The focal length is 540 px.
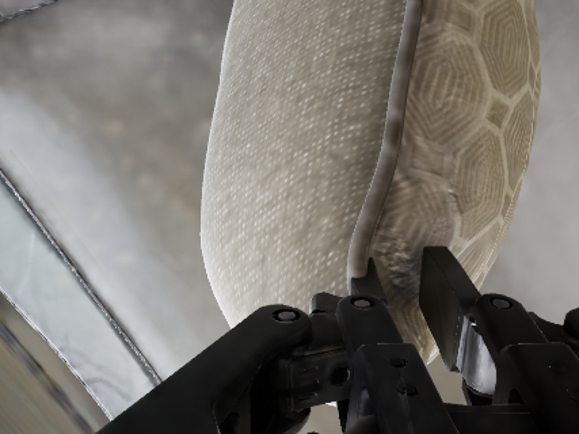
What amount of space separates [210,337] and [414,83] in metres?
0.43

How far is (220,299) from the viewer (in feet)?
0.75

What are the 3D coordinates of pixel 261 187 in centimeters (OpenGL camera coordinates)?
(-1.0, 1.0, -19.5)

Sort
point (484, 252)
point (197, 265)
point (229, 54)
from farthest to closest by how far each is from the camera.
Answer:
point (197, 265), point (229, 54), point (484, 252)

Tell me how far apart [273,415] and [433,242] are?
0.266 ft

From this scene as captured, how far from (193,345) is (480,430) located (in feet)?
1.58

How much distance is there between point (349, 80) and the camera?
7.23 inches

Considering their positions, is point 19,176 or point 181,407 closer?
point 181,407

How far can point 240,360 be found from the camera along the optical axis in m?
0.10

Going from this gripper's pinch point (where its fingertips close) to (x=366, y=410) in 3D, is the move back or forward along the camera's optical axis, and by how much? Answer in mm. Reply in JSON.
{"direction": "back", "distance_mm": 68}

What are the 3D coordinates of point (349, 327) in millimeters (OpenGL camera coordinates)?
(13, -23, -115)

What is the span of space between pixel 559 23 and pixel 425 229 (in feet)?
2.08

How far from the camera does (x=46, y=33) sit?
0.55 meters

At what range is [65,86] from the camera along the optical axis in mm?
529

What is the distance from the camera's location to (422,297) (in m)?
0.17

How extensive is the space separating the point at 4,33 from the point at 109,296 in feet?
0.91

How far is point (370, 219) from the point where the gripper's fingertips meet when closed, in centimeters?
2.5

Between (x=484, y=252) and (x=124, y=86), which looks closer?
(x=484, y=252)

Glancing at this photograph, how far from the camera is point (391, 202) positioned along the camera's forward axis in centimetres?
16.5

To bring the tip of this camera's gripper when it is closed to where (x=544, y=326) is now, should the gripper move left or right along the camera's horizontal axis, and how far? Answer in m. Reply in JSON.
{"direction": "right", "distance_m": 0.027}

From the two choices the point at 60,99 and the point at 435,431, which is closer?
the point at 435,431

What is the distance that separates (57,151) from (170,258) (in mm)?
148

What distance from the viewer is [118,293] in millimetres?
524

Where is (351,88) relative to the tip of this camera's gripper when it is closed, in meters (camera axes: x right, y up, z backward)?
(-0.011, 0.060, -0.011)

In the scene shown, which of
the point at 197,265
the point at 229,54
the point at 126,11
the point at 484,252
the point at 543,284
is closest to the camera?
the point at 484,252

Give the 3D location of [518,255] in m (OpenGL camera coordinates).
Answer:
(0.342, -0.058, -0.810)

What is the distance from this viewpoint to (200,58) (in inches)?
24.75
